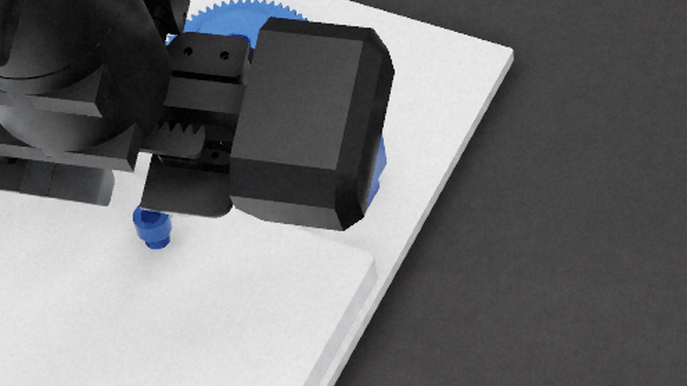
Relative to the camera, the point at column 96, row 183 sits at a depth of 90.7cm.
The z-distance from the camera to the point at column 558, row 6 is 101.4cm.
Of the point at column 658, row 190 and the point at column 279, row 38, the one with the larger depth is the point at column 658, row 190.
